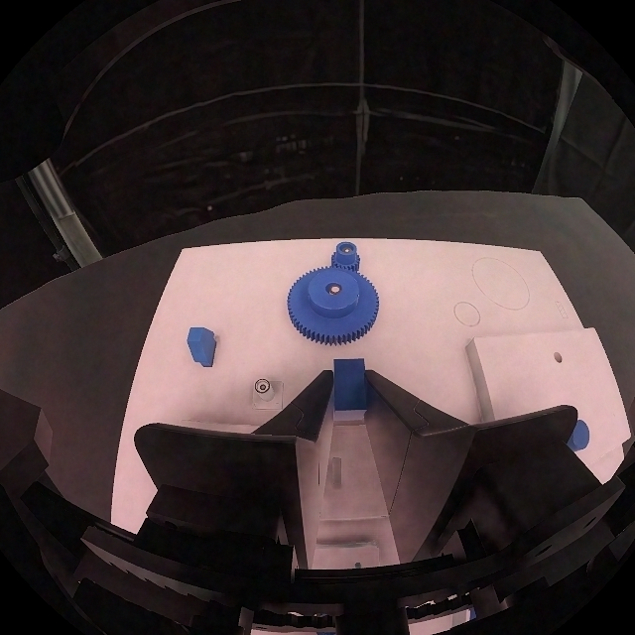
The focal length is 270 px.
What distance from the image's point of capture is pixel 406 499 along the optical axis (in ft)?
0.182

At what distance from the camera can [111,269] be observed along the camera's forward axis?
0.229 m

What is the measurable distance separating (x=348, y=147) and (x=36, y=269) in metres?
1.009

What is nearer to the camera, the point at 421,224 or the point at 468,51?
the point at 421,224

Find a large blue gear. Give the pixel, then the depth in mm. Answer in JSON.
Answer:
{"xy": [310, 310], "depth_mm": 176}

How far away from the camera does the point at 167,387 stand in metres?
0.155

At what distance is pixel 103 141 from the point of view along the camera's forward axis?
36.9 cm

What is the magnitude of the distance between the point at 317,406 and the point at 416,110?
853 mm

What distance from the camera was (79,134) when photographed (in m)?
0.325

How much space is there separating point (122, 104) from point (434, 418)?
27.44 inches

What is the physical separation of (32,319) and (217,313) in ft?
0.918

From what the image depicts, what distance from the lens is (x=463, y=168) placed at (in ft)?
2.463

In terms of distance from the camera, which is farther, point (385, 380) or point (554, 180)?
point (554, 180)

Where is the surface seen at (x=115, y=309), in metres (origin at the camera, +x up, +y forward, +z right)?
(0.008, 0.205, -0.189)

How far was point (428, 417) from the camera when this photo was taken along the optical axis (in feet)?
0.201

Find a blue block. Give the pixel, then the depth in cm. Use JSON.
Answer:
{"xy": [204, 342], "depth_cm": 15.2}

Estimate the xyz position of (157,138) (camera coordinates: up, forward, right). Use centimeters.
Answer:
(39.6, 43.4, -35.4)

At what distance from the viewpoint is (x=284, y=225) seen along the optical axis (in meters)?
0.249
